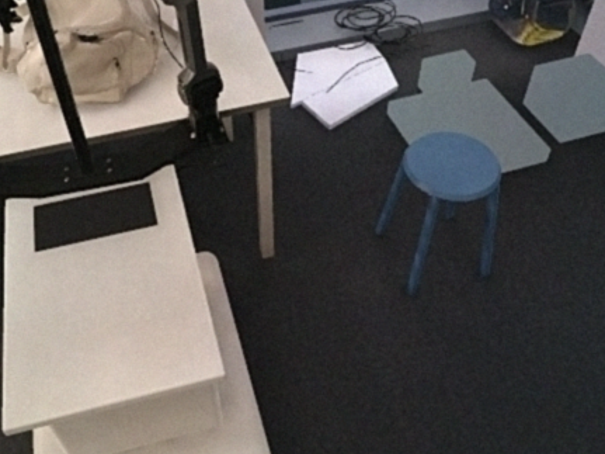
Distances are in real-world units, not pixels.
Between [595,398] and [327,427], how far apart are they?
762 mm

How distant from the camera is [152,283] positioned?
1337 mm

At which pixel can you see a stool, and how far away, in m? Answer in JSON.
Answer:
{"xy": [452, 153], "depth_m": 2.009}

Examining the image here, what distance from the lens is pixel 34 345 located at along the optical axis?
1.242m

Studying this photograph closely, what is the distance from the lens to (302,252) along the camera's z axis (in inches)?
91.06

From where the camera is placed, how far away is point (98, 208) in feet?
4.769

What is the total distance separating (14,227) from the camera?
1.420 meters

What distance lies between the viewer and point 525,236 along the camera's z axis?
93.58 inches

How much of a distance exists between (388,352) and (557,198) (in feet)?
2.992

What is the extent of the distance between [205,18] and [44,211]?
0.811m

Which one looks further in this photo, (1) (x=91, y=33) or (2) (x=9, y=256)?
(1) (x=91, y=33)

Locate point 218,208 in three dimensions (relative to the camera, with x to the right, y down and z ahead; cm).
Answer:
(-31.5, -6.9, 242.9)

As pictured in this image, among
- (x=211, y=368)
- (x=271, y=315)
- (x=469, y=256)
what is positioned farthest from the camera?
(x=469, y=256)

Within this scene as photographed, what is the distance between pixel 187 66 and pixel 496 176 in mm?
974

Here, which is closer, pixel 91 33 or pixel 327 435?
pixel 91 33

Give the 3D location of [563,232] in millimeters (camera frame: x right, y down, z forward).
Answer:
(890, 11, 2392)

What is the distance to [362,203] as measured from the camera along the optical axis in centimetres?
246.0

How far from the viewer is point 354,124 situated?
107.50 inches
